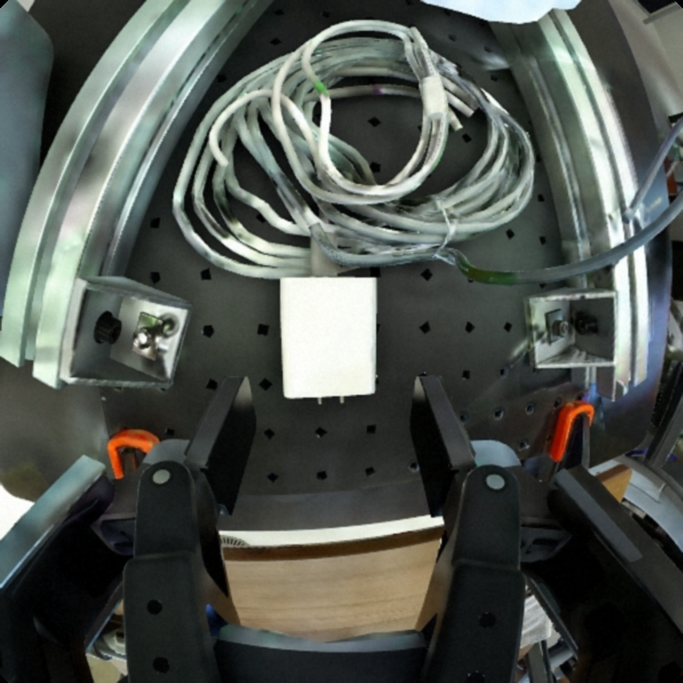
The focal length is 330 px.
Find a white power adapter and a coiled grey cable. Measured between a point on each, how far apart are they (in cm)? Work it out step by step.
White power adapter: pixel (318, 324), depth ≈ 12.6 cm
Coiled grey cable: pixel (475, 199), depth ≈ 13.1 cm
Difference across the image ≈ 9.0 cm
Depth difference = 13.1 − 12.6 = 0.5 cm
Distance = √(difference across the image² + depth difference²) = √(9.0² + 0.5²) = 9.0 cm
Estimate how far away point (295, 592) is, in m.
0.195
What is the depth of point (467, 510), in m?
0.050
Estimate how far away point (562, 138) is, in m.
0.133
